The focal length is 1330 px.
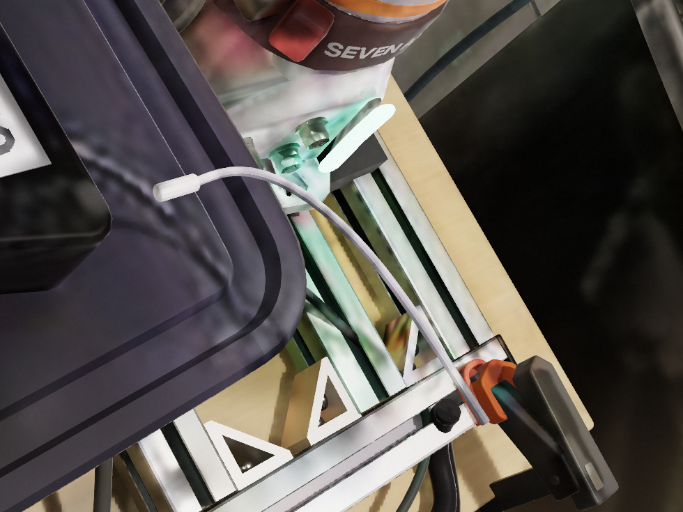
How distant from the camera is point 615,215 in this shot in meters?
1.021

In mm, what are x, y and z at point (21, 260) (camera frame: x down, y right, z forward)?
(1, -105, 439)

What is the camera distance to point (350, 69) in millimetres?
650

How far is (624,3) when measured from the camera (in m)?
0.969

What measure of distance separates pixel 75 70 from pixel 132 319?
103 millimetres

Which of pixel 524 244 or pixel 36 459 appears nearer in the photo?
pixel 36 459

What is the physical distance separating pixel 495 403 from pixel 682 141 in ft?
0.994

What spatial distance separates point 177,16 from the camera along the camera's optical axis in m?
0.629

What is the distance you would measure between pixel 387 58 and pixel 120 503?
0.855ft

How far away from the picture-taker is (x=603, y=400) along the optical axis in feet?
3.527

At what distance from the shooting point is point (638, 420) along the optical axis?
1.049 meters

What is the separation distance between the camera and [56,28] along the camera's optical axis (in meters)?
0.522

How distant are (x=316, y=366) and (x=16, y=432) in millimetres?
294

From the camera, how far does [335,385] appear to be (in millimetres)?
729

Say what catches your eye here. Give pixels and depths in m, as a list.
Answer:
- dark teal cable [419, 84]: 1.021 m

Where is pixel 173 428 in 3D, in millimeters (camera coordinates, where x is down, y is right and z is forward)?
(87, -84, 670)

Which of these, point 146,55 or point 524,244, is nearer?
point 146,55

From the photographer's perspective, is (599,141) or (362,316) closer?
(362,316)
